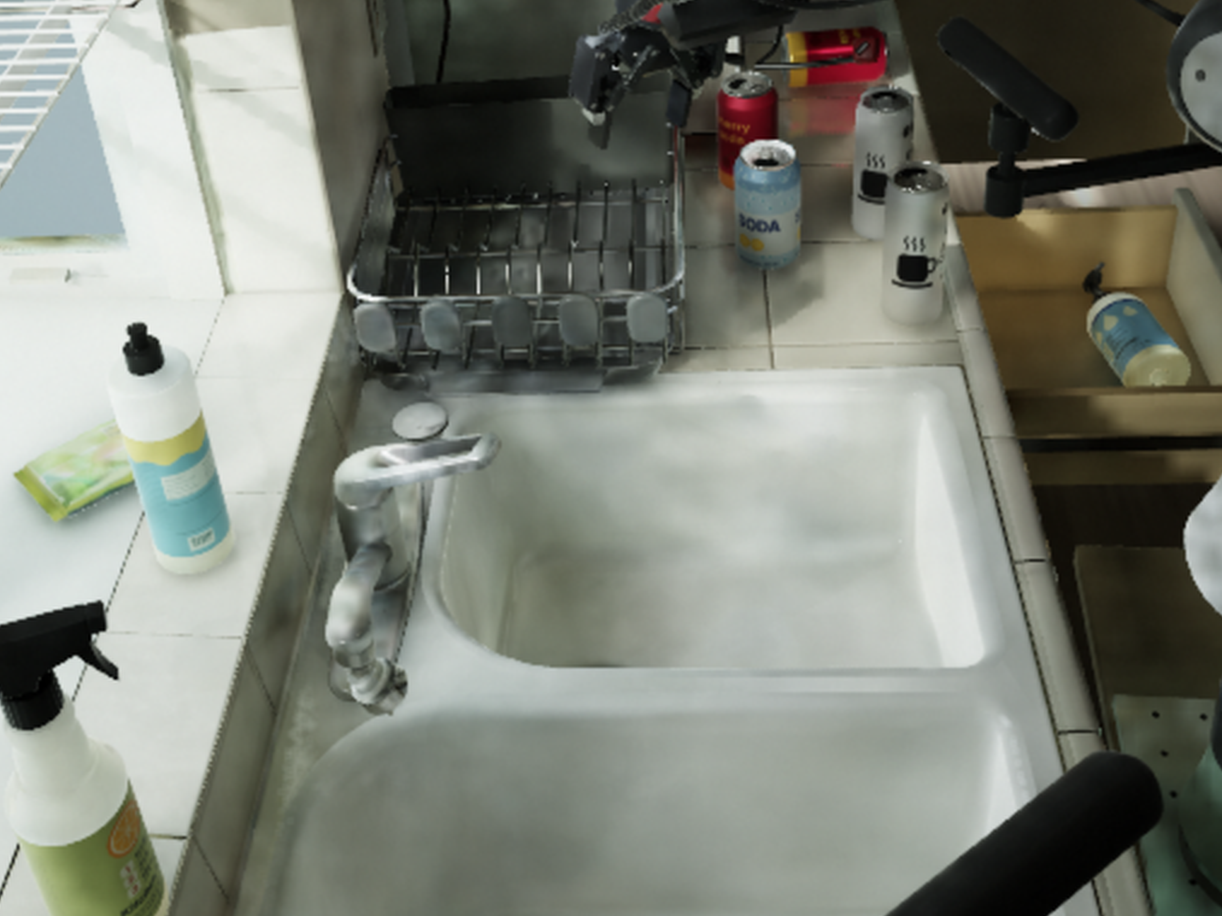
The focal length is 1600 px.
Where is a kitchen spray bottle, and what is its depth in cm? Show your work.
Location: (87, 806)
Endpoints: (19, 841), (136, 800)
Size in pixels = √((136 - 19)² + (841 - 800)²) = 124 px
Physical size ≈ 6.6 cm
Distance = focal length × physical size / size in pixels = 1600 × 6.6 / 124 = 85.2 cm
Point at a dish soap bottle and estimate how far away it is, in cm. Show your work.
Location: (157, 408)
Endpoints: (132, 472), (211, 450)
Size in pixels = √((211 - 132)² + (472 - 450)²) = 82 px
Physical size ≈ 5.8 cm
Distance = focal length × physical size / size in pixels = 1600 × 5.8 / 82 = 113.2 cm
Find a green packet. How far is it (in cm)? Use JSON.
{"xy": [56, 488], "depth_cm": 126.9}
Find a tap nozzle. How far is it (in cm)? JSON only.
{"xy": [382, 685], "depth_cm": 103.4}
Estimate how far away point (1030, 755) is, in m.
1.111
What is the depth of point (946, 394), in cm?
144.0
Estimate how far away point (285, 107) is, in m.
1.398
